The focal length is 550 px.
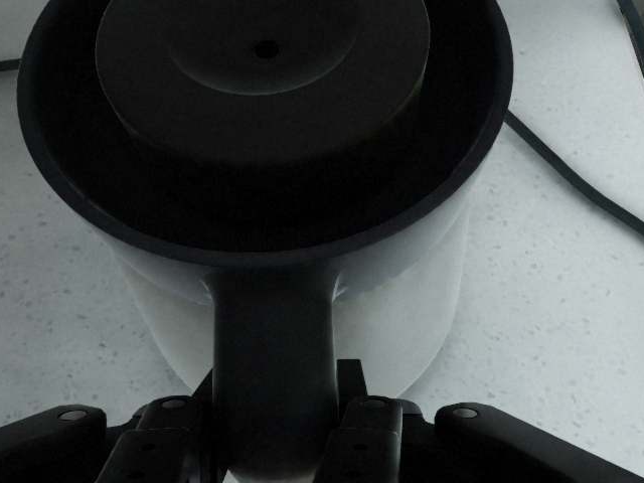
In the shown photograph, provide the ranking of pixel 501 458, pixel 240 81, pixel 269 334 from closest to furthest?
pixel 501 458 → pixel 269 334 → pixel 240 81

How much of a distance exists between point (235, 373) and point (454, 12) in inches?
4.98

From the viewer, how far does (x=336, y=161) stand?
132 mm

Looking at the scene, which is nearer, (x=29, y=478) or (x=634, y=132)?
(x=29, y=478)

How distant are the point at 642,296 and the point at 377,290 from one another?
0.21 metres

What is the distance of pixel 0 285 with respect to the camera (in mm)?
311

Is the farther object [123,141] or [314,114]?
[123,141]

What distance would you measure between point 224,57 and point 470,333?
20.4cm

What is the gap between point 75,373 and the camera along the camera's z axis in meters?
0.29

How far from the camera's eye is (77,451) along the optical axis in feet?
0.35

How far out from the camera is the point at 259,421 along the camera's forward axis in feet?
0.38

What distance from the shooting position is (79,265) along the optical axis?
31.5cm

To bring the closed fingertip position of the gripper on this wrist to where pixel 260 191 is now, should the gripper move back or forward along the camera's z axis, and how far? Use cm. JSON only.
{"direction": "back", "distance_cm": 2.5}

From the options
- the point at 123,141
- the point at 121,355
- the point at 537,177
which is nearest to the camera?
the point at 123,141

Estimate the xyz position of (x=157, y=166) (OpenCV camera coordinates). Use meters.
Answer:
(-0.043, -0.019, 0.145)

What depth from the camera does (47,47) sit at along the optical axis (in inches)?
6.19

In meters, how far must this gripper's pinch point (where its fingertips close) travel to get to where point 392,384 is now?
0.08

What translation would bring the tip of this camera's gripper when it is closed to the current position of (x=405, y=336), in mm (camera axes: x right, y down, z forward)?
(39, -10, 35)

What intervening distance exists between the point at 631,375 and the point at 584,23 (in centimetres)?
25.1

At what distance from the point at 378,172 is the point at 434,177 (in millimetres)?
17

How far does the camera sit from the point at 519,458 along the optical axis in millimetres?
92

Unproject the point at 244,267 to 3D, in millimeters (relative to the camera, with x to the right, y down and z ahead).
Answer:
(-17, 6, 121)

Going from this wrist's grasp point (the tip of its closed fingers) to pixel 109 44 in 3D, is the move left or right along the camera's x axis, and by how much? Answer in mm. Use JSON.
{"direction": "left", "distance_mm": 45}

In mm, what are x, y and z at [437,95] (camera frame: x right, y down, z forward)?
(36, -46, 172)

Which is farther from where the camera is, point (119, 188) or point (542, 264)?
point (542, 264)

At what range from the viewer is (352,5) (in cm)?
14.6

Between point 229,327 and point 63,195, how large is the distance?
5.0cm
